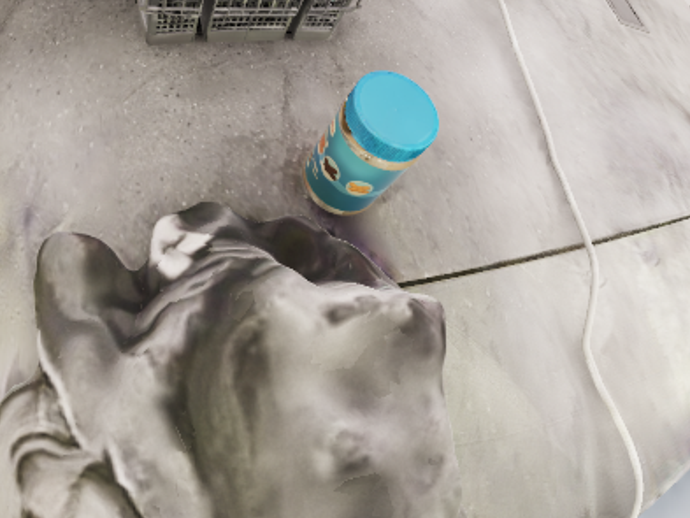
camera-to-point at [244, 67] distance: 46.1cm
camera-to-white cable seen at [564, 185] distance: 57.3cm
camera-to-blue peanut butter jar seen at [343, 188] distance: 40.1cm
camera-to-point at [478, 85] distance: 58.7cm
